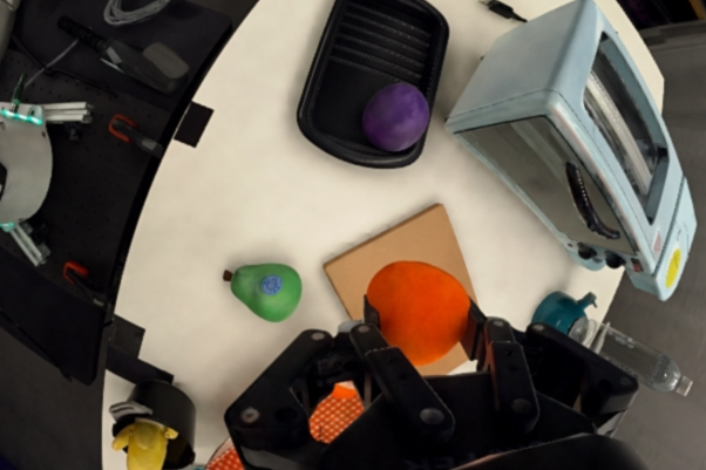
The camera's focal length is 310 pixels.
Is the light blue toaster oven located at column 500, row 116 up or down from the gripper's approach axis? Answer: up
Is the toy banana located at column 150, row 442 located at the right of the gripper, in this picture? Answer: nope
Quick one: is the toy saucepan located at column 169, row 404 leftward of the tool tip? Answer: yep
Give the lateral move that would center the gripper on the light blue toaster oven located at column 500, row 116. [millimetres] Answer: right 103
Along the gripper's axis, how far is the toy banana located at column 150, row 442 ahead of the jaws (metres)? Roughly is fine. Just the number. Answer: 0.04
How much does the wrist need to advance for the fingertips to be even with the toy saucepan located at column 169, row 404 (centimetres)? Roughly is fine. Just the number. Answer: 9
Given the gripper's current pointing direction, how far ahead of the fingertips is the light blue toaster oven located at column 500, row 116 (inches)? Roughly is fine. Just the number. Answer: 5
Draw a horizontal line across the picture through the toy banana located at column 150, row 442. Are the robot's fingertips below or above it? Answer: above
